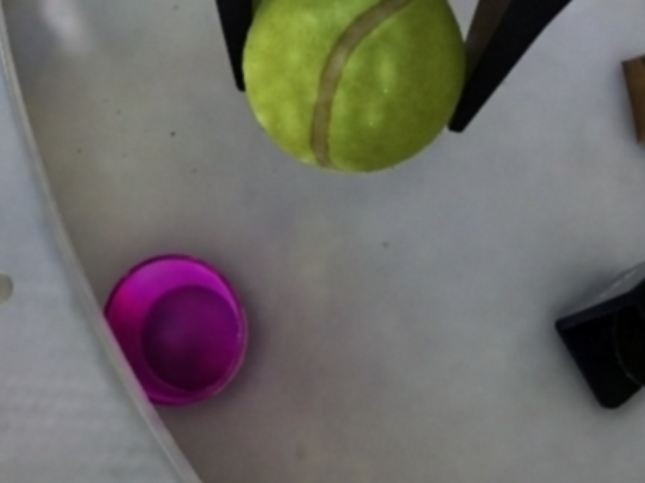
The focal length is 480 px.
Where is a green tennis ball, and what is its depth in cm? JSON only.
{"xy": [398, 66], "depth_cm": 10.5}
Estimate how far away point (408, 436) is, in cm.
18.8
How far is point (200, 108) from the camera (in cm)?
23.6
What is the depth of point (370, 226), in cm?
22.2
